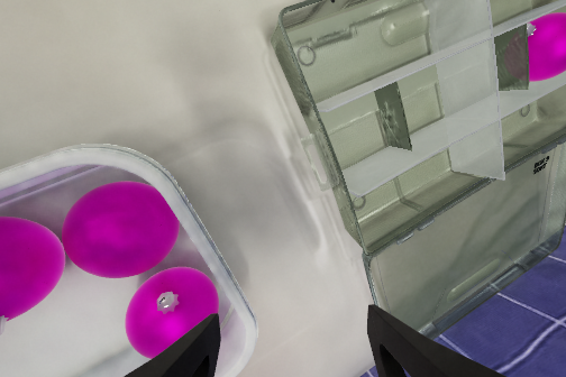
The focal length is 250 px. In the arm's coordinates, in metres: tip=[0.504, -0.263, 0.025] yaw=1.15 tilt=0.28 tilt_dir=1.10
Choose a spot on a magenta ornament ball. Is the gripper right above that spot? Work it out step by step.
Magenta ornament ball: at (129, 214)
Spot straight below the gripper: (252, 222)
Error right in the image ≈ -0.072 m
Error up in the image ≈ 0.036 m
Image right, in the arm's axes = (cos(yaw), sin(yaw)) = (cos(1.15), sin(1.15)) = (0.408, 0.913)
Image up, in the arm's axes = (-sin(yaw), cos(yaw)) = (-0.913, 0.408)
Move = error right · image right + error up · image up = -0.072 · (0.408, 0.913) + 0.036 · (-0.913, 0.408) = (-0.062, -0.051) m
New position = tip + move = (0.504, -0.263) + (-0.062, -0.051) = (0.442, -0.314) m
Length of the move = √((-0.062)² + (-0.051)²) = 0.080 m
Lined up (within 0.02 m)? 0.080 ≥ 0.02, so no
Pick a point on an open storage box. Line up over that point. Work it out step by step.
Open storage box: at (469, 84)
Spot straight below the gripper: (252, 222)
Error right in the image ≈ 0.189 m
Error up in the image ≈ 0.114 m
Image right, in the arm's axes = (cos(yaw), sin(yaw)) = (cos(1.15), sin(1.15)) = (0.408, 0.913)
Image up, in the arm's axes = (-sin(yaw), cos(yaw)) = (-0.913, 0.408)
Move = error right · image right + error up · image up = 0.189 · (0.408, 0.913) + 0.114 · (-0.913, 0.408) = (-0.027, 0.219) m
New position = tip + move = (0.504, -0.263) + (-0.027, 0.219) = (0.477, -0.044) m
Length of the move = √((-0.027)² + 0.219²) = 0.221 m
Lined up before the move (within 0.02 m)? 0.221 ≥ 0.02, so no
